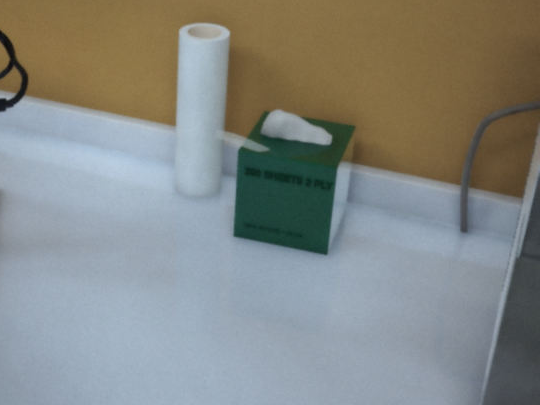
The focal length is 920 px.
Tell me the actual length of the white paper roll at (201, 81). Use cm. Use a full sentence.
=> Lengthwise, the white paper roll at (201, 81) comes in at around 22.2 centimeters.
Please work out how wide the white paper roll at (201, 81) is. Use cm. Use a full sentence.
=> In reality, the white paper roll at (201, 81) is 6.0 centimeters wide.
